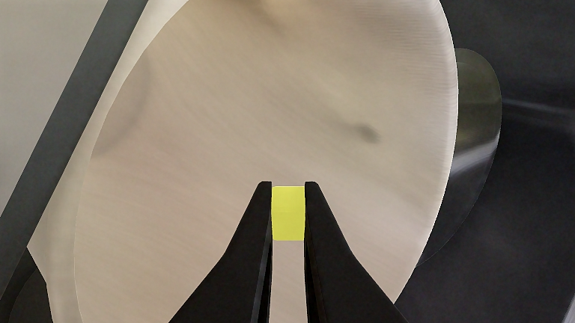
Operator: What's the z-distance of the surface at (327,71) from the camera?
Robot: About 0.243 metres.
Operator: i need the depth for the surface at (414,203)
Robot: About 0.223 metres.
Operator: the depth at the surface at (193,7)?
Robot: About 0.284 metres.
